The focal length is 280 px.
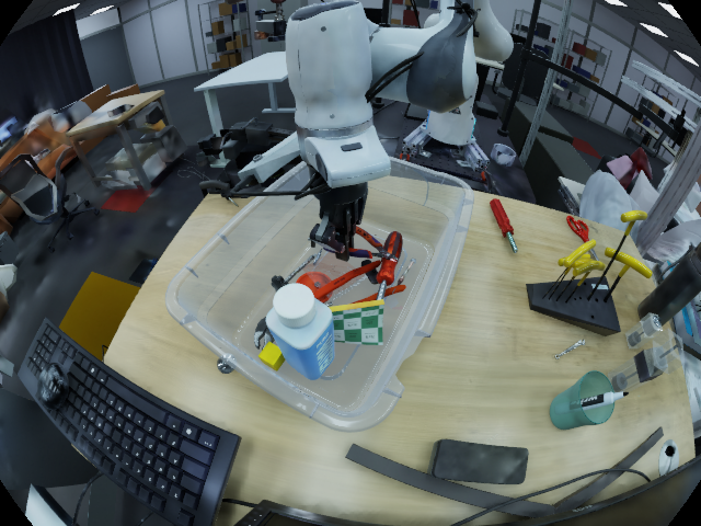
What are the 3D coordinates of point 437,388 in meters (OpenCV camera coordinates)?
(0.118, 0.170, 0.348)

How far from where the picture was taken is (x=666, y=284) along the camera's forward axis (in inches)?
12.73

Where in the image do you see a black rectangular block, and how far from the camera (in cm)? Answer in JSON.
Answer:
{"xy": [450, 462], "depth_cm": 25.7}

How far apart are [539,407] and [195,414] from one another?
19.32 inches

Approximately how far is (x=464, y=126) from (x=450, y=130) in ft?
0.16

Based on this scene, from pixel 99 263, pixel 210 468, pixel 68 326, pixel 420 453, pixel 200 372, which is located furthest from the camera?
pixel 99 263

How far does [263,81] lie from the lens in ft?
5.00

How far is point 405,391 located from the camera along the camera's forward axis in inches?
13.63

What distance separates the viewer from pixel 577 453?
25.8 cm

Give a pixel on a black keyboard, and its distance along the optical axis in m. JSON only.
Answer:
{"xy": [152, 438], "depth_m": 0.224}

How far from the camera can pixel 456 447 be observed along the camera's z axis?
0.27 meters

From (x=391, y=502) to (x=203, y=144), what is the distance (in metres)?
0.75

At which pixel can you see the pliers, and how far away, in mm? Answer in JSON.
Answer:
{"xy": [326, 290], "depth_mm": 423}

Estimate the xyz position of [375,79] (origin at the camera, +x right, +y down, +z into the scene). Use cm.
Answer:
(2.8, -20.6, 27.2)

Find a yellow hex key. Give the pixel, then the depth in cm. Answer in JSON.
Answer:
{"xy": [625, 218], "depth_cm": 26.2}

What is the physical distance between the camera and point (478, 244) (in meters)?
0.52

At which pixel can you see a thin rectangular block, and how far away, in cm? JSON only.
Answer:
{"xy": [362, 323], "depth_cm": 36.7}

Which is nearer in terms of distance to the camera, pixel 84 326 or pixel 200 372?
pixel 200 372

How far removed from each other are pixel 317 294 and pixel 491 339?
0.28m

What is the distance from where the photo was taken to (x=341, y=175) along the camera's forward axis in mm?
254

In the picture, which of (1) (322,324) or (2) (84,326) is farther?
(2) (84,326)

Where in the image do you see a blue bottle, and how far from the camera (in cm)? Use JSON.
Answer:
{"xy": [301, 356], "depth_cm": 27.5}

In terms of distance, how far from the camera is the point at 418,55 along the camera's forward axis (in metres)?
0.22
